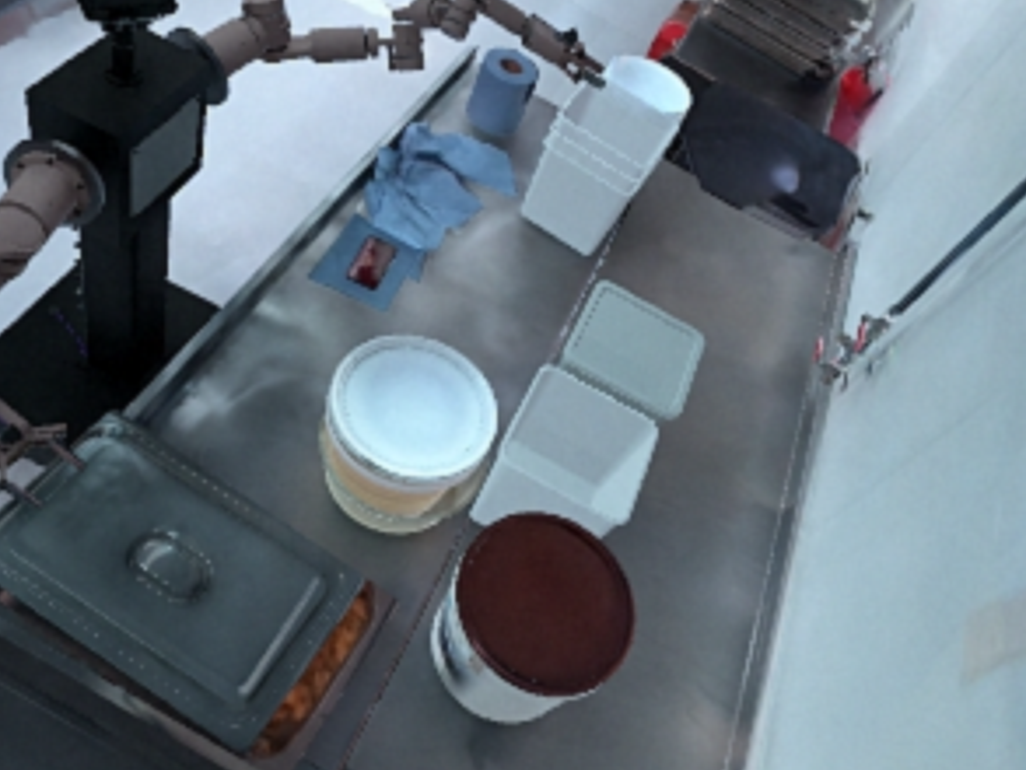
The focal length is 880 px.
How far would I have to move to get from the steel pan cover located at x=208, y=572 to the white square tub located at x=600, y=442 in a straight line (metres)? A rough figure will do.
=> 0.7
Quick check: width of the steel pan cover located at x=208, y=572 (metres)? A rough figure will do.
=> 0.3
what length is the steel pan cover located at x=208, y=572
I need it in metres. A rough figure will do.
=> 0.5
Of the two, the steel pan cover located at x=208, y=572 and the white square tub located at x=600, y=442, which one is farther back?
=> white square tub
